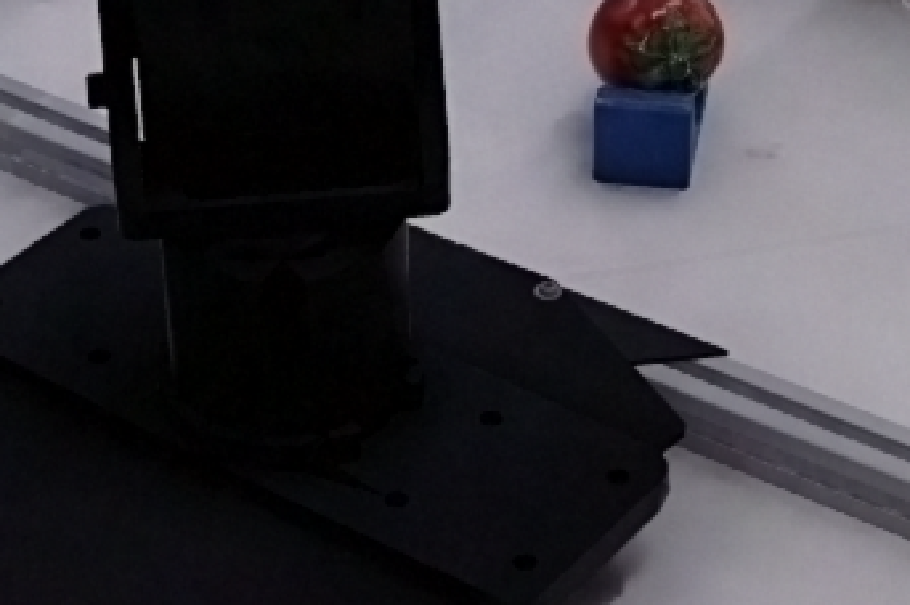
I want to know how far the blue block is from the camera. (in centimeters) Reply in plain English. Answer: The blue block is at a depth of 91.2 centimetres.
Not the length, the width: how wide is the blue block in centimeters? Reply in plain English. Answer: Measured across, the blue block comes to 3.3 centimetres.
The red tomato is how far from the camera in centimeters? Reply in plain English. Answer: The z-distance from the camera to the red tomato is 90.4 centimetres.
